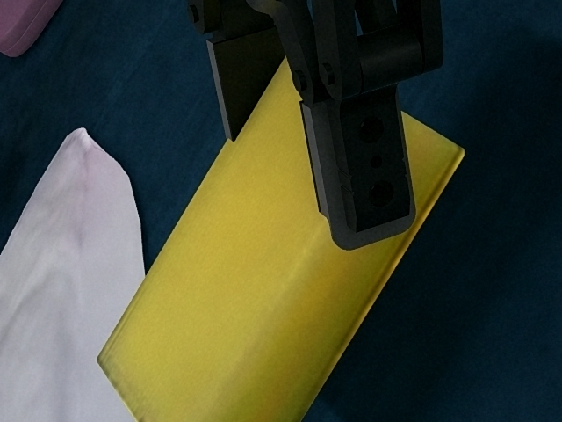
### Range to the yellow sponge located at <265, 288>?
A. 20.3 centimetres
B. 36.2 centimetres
B

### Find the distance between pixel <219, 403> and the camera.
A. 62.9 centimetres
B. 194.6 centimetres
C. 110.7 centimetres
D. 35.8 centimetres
D

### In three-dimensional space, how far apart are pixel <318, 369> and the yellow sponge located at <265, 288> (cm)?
2.4 centimetres

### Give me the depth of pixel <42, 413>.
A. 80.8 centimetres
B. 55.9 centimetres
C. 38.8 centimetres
B

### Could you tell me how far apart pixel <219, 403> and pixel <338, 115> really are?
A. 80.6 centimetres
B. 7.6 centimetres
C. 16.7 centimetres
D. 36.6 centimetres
B

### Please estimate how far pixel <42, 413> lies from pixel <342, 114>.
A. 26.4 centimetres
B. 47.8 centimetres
A

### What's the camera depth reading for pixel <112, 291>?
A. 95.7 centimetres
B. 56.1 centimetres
B

